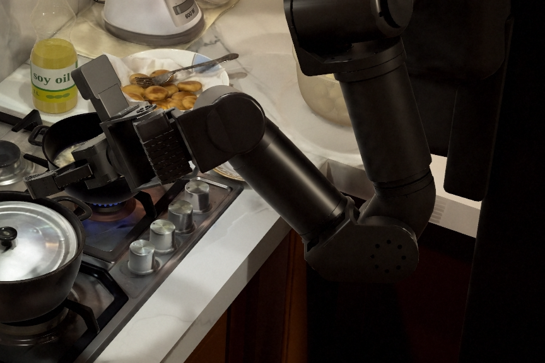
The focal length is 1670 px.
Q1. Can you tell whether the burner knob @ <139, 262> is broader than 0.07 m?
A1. No

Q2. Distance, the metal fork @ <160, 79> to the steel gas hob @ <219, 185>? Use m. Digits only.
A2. 0.29

